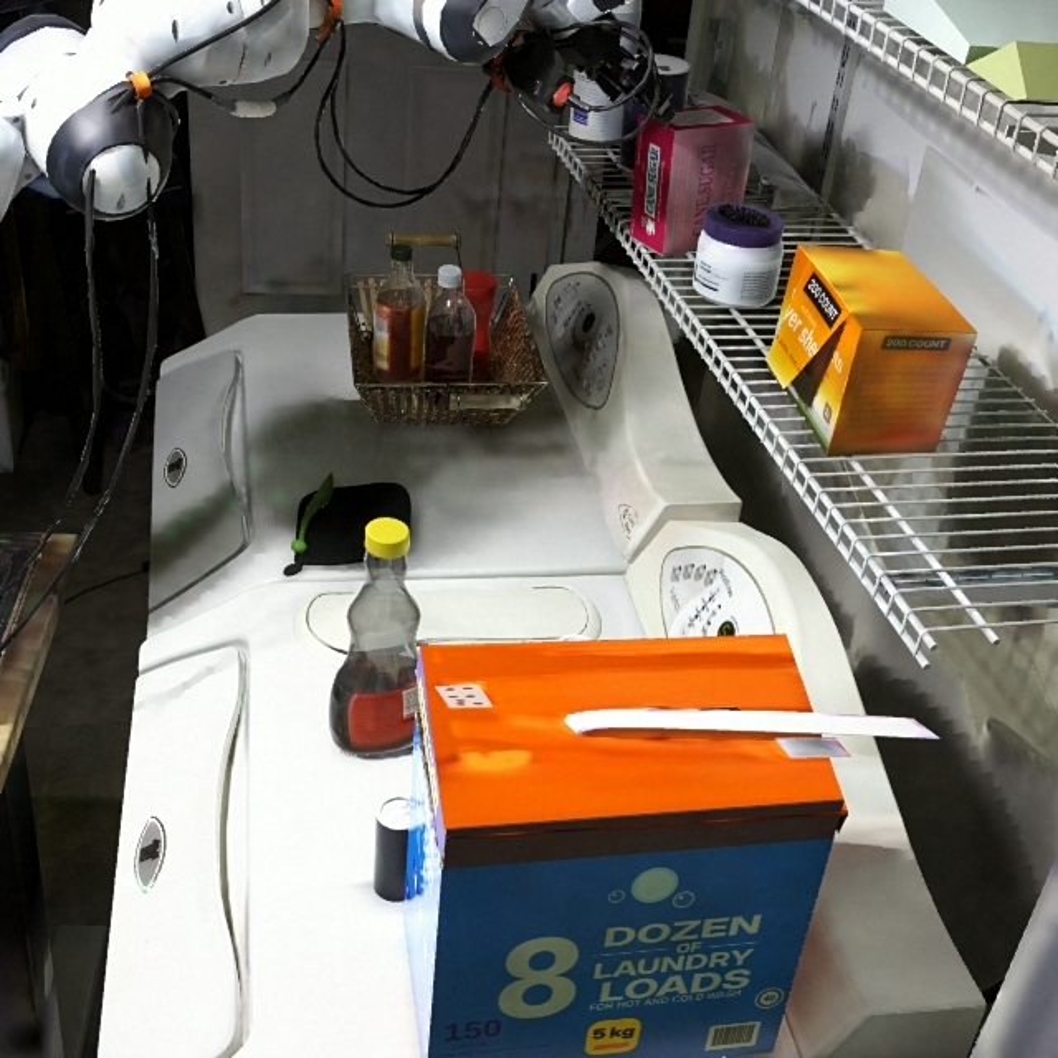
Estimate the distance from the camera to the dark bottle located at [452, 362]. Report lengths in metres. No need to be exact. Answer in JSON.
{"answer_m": 1.9}
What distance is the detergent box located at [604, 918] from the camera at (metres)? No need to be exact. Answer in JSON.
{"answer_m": 1.0}
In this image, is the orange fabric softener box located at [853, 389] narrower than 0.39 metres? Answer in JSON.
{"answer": true}
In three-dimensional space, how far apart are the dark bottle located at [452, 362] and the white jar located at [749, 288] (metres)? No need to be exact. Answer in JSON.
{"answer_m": 0.5}
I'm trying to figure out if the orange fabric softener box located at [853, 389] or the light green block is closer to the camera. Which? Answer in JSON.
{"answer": "light green block"}
